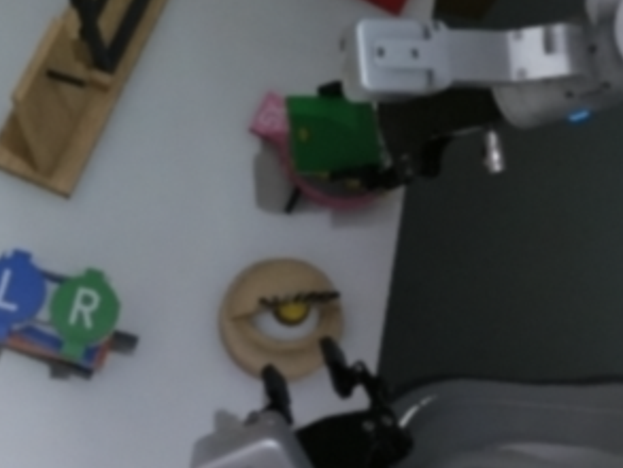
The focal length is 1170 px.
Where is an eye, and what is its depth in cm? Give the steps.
Position in the image: (243, 332)
Edges: (236, 365), (325, 276)
Size in the image = sqrt((325 - 236)^2 + (365 - 276)^2) = 126 px
Physical size ≈ 8.8 cm
Distance = focal length * physical size / size in the image = 1170 * 8.8 / 126 = 81.7 cm
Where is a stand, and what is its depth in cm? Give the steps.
Position in the image: (75, 45)
Edges: (64, 15), (140, 52)
Size in the image = sqrt((140 - 64)^2 + (52 - 15)^2) = 85 px
Physical size ≈ 6.6 cm
Distance = focal length * physical size / size in the image = 1170 * 6.6 / 85 = 90.8 cm
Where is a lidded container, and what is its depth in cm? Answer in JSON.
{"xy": [71, 303], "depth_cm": 74.8}
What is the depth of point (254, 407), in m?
0.821
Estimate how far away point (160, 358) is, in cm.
82.3
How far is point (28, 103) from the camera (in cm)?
76.2
